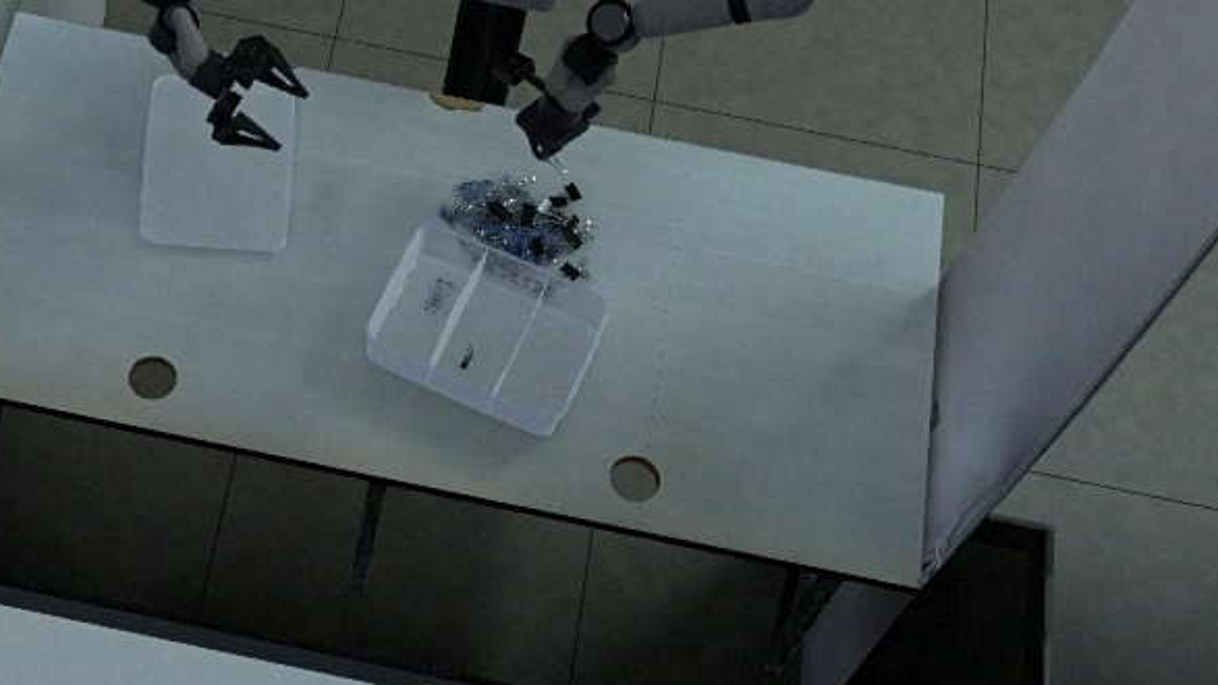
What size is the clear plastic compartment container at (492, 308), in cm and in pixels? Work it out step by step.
Actual size ≈ 28.7 cm
Edge pixels: (388, 285), (584, 372)
Apparent size = sqrt((584 - 388)^2 + (372 - 285)^2) = 214 px
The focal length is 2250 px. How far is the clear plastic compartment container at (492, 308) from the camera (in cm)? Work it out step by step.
Depth = focal length * actual size / apparent size = 2250 * 28.7 / 214 = 301.8 cm
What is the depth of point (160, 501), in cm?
368.5
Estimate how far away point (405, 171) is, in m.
3.152
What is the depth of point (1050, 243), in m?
2.653
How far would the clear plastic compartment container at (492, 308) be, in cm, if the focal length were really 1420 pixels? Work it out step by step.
Depth = focal length * actual size / apparent size = 1420 * 28.7 / 214 = 190.4 cm
